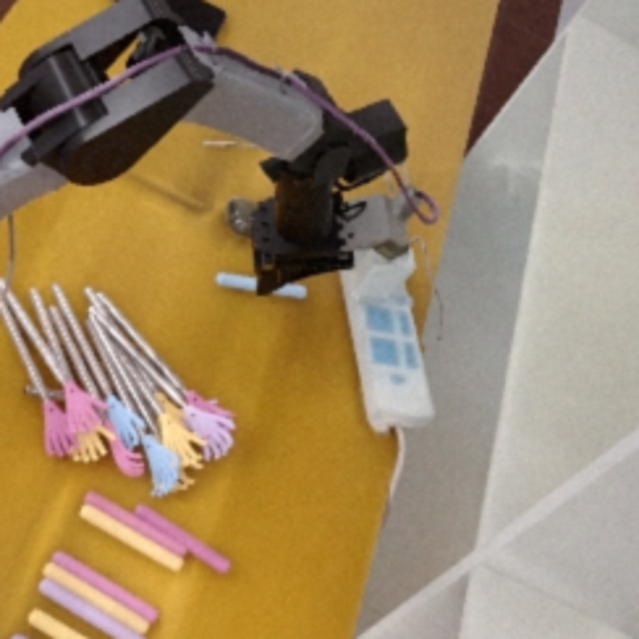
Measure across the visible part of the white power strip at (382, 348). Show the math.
Real size ≈ 7.3 cm
Endpoints: (356, 354), (418, 341)
Size in the image = √((418 - 356)² + (354 - 341)²) = 63 px
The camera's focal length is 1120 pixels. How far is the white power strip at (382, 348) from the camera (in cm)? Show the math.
Depth = focal length · real size / size in the image = 1120 · 7.3 / 63 = 129.8 cm
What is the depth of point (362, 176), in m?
1.08
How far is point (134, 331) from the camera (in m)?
1.12
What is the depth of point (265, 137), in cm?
93.1
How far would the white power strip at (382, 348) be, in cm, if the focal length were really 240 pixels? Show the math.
Depth = focal length · real size / size in the image = 240 · 7.3 / 63 = 27.8 cm
